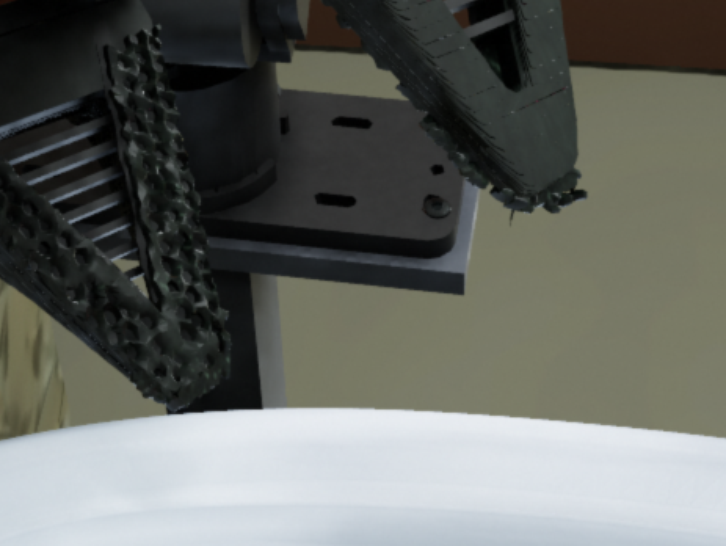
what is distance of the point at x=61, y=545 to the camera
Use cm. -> 62.6 centimeters.
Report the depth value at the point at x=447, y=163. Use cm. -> 70.4 centimeters.
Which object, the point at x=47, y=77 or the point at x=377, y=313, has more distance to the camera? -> The point at x=377, y=313.
